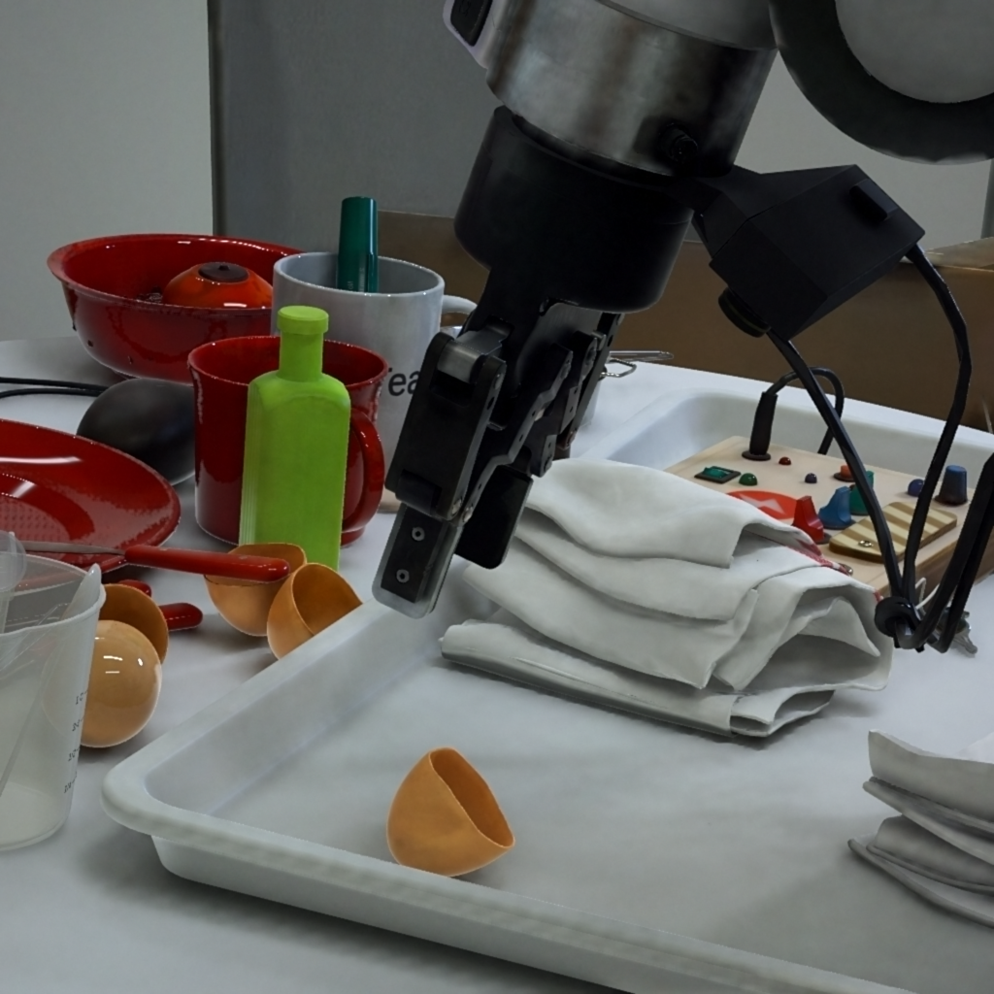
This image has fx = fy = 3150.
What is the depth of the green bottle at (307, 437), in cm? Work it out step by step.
Real size ≈ 4.7 cm
Opposite edges: (245, 433), (348, 441)
Apparent size = √((348 − 245)² + (441 − 433)²) = 103 px
Depth = focal length × real size / apparent size = 3150 × 4.7 / 103 = 143.7 cm
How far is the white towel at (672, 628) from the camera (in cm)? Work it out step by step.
Real size ≈ 9.9 cm
Opposite edges: (647, 716), (712, 489)
Apparent size = √((712 − 647)² + (716 − 489)²) = 236 px
Depth = focal length × real size / apparent size = 3150 × 9.9 / 236 = 132.1 cm
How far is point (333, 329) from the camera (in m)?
1.502
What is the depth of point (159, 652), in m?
1.248
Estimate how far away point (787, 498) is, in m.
1.455
